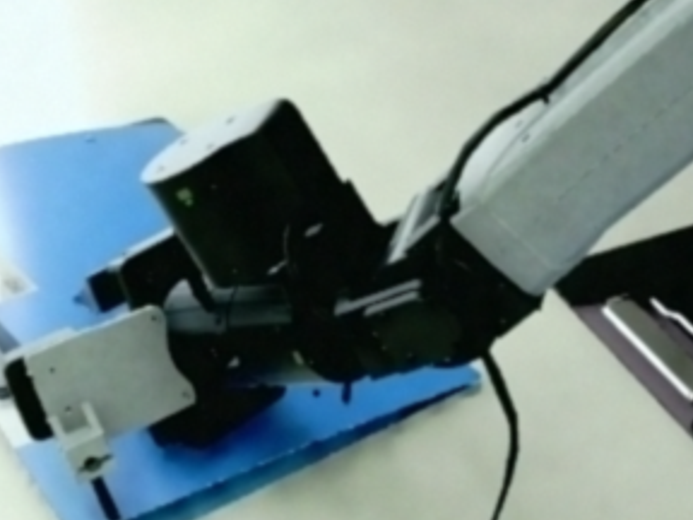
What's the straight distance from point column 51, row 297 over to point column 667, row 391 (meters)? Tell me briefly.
Roughly 0.350 meters.
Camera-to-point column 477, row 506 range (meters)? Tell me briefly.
About 0.704 meters from the camera.
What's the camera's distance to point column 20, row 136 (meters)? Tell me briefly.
Somewhere near 1.158 meters.
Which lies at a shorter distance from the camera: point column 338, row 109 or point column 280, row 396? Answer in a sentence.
Point column 280, row 396 is closer.
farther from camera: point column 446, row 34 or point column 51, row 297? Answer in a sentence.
Point column 446, row 34 is farther.
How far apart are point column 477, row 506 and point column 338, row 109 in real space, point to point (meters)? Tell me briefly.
About 0.487 meters.
